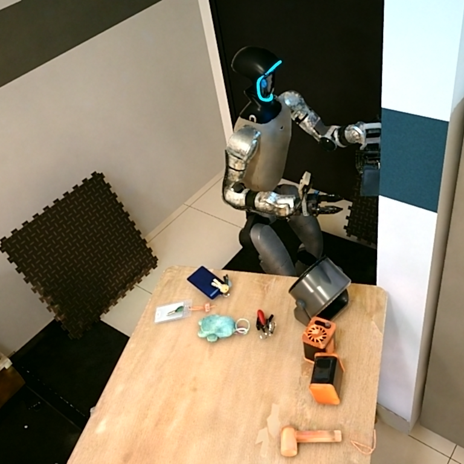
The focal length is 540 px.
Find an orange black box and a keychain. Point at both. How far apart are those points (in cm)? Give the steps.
Orange black box: pixel (332, 372), depth ≈ 127.7 cm
Keychain: pixel (171, 311), depth ≈ 157.3 cm
Offset across the image ≈ 44.3 cm
Depth offset = 157.3 - 127.7 = 29.6 cm
Straight-line distance = √(offset across the image² + depth offset²) = √(44.3² + 29.6²) = 53.3 cm
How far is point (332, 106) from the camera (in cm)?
265.5
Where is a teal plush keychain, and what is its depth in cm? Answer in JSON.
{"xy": [223, 330], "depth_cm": 147.9}
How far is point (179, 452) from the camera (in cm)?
126.9
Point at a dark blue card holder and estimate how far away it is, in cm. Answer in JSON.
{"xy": [203, 277], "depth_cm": 162.5}
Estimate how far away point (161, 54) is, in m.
2.657
